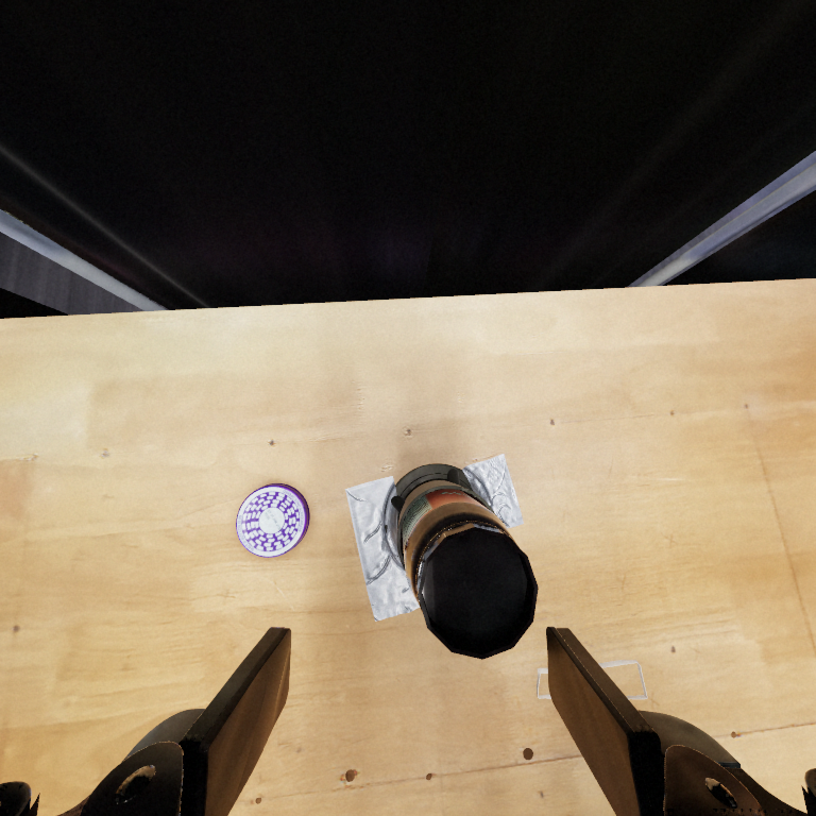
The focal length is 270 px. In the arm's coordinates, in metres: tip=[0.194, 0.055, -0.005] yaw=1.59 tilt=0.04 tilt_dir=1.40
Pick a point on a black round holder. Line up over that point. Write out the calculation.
Black round holder: at (419, 480)
Where the gripper would land: (411, 571)
Error right in the picture ~ 0.014 m
Error up in the picture ~ 0.037 m
Picture right, in the arm's axes = (cos(yaw), sin(yaw)) = (cos(1.59), sin(1.59)) = (-0.019, 1.000)
Picture up, in the arm's axes = (-sin(yaw), cos(yaw)) = (-1.000, -0.019)
Move = error right * picture right + error up * picture up = 0.014 * (-0.019, 1.000) + 0.037 * (-1.000, -0.019) = (-0.037, 0.013) m
Goal = tip + move = (0.194, 0.055) + (-0.037, 0.013) = (0.157, 0.068) m
Length of the move = sqrt((-0.037)**2 + 0.013**2) = 0.039 m
Already lined up (within 0.02 m)? 0.039 >= 0.02, so no
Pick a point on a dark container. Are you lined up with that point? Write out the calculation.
Dark container: at (479, 589)
Where the gripper would land: (411, 571)
Error right in the picture ~ 0.035 m
Error up in the picture ~ -0.004 m
Picture right, in the arm's axes = (cos(yaw), sin(yaw)) = (cos(1.59), sin(1.59)) = (-0.019, 1.000)
Picture up, in the arm's axes = (-sin(yaw), cos(yaw)) = (-1.000, -0.019)
Move = error right * picture right + error up * picture up = 0.035 * (-0.019, 1.000) + (-0.004) * (-1.000, -0.019) = (0.003, 0.035) m
Goal = tip + move = (0.194, 0.055) + (0.003, 0.035) = (0.197, 0.090) m
Length of the move = sqrt(0.003**2 + 0.035**2) = 0.035 m
Lined up (within 0.02 m)? 0.035 >= 0.02, so no
